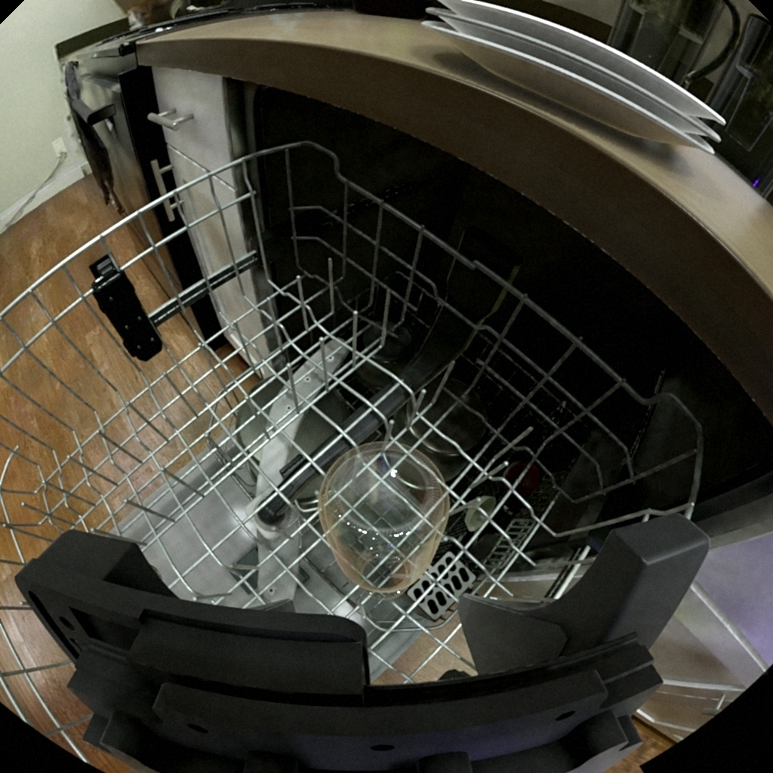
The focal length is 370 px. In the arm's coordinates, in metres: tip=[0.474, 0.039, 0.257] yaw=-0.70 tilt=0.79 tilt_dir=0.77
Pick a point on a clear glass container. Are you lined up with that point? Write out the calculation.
Clear glass container: at (371, 497)
Where the gripper would land if it went straight down: (356, 589)
Error right in the picture ≈ 0.002 m
Error up in the picture ≈ 0.058 m
Picture right, in the arm's axes = (cos(yaw), sin(yaw)) = (cos(-0.70), sin(-0.70)) = (0.765, -0.644)
Picture up, in the arm's axes = (-sin(yaw), cos(yaw)) = (0.644, 0.765)
Move = error right * picture right + error up * picture up = 0.002 * (0.765, -0.644) + 0.058 * (0.644, 0.765) = (0.039, 0.043) m
New position = tip + move = (0.474, 0.039) + (0.039, 0.043) = (0.513, 0.082) m
Length of the move = sqrt(0.039^2 + 0.043^2) = 0.058 m
Lined up (within 0.02 m)? 0.058 >= 0.02, so no
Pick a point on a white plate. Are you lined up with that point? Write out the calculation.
White plate: at (497, 59)
Where the gripper would land if it went straight down: (356, 589)
Error right in the picture ≈ 0.049 m
Error up in the picture ≈ 0.211 m
Picture right, in the arm's axes = (cos(yaw), sin(yaw)) = (cos(-0.70), sin(-0.70)) = (0.765, -0.644)
Picture up, in the arm's axes = (-sin(yaw), cos(yaw)) = (0.644, 0.765)
Move = error right * picture right + error up * picture up = 0.049 * (0.765, -0.644) + 0.211 * (0.644, 0.765) = (0.173, 0.130) m
New position = tip + move = (0.474, 0.039) + (0.173, 0.130) = (0.647, 0.169) m
Length of the move = sqrt(0.173^2 + 0.130^2) = 0.216 m
Lined up (within 0.02 m)? 0.216 >= 0.02, so no
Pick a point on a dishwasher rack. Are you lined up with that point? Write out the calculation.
Dishwasher rack: at (470, 286)
Where the gripper would land if it went straight down: (356, 589)
Error right in the picture ≈ 0.106 m
Error up in the picture ≈ 0.262 m
Picture right, in the arm's axes = (cos(yaw), sin(yaw)) = (cos(-0.70), sin(-0.70)) = (0.765, -0.644)
Picture up, in the arm's axes = (-sin(yaw), cos(yaw)) = (0.644, 0.765)
Move = error right * picture right + error up * picture up = 0.106 * (0.765, -0.644) + 0.262 * (0.644, 0.765) = (0.250, 0.132) m
New position = tip + move = (0.474, 0.039) + (0.250, 0.132) = (0.724, 0.171) m
Length of the move = sqrt(0.250^2 + 0.132^2) = 0.283 m
Lined up (within 0.02 m)? 0.283 >= 0.02, so no
